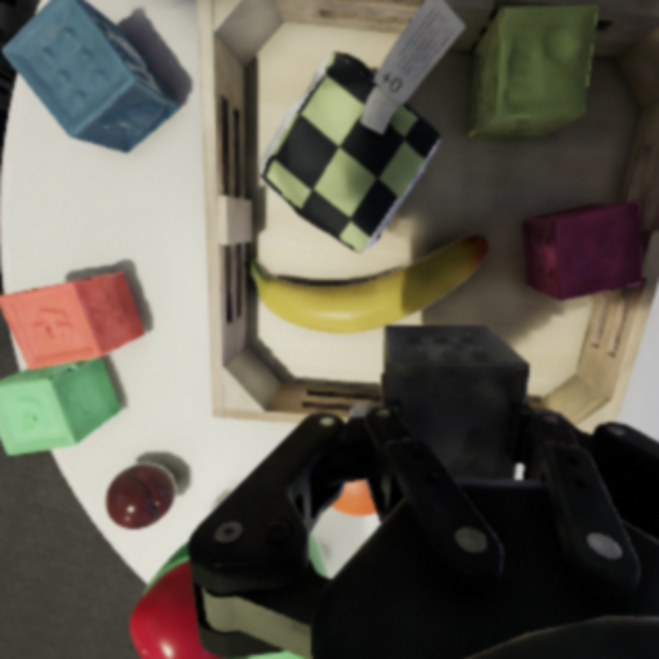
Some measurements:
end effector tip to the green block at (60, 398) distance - 281 mm
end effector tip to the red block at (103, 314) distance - 251 mm
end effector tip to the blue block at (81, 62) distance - 275 mm
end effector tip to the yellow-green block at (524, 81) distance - 184 mm
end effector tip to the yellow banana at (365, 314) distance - 100 mm
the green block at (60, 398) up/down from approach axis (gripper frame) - down 47 mm
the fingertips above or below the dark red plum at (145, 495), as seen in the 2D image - above
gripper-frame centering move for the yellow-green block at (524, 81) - right 54 mm and up 156 mm
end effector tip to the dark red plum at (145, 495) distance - 274 mm
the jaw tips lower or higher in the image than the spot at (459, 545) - higher
